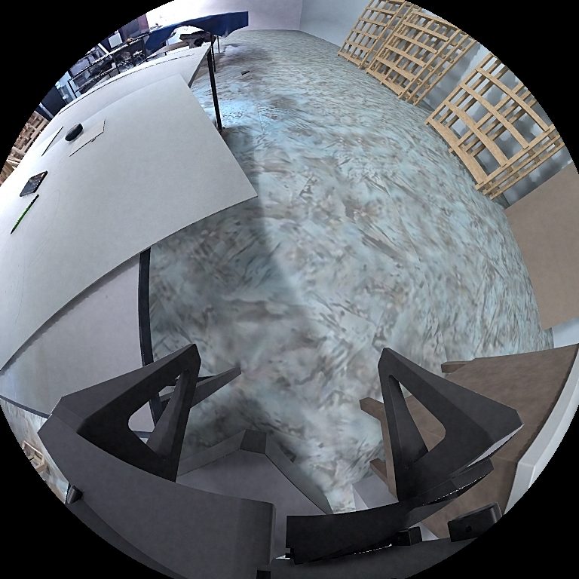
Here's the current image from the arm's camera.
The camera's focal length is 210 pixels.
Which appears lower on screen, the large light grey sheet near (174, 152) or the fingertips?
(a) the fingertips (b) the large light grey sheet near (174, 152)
(a) the fingertips
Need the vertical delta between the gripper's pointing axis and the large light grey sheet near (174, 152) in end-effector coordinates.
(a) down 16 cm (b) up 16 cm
(b) up 16 cm
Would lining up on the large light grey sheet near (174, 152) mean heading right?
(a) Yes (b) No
(b) No
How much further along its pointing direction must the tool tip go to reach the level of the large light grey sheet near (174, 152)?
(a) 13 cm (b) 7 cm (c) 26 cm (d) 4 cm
(c) 26 cm
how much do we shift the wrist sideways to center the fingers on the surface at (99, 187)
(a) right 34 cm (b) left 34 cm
(b) left 34 cm
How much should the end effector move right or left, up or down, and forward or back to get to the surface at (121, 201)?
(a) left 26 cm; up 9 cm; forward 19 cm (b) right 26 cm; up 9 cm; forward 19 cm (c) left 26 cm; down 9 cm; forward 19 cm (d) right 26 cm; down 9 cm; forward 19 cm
(a) left 26 cm; up 9 cm; forward 19 cm
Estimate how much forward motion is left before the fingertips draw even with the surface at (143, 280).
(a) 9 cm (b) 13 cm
(b) 13 cm
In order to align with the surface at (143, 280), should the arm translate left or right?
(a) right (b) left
(b) left
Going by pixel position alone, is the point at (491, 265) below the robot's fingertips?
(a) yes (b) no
(b) no
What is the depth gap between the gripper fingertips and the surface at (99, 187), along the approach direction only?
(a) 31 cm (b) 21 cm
(b) 21 cm
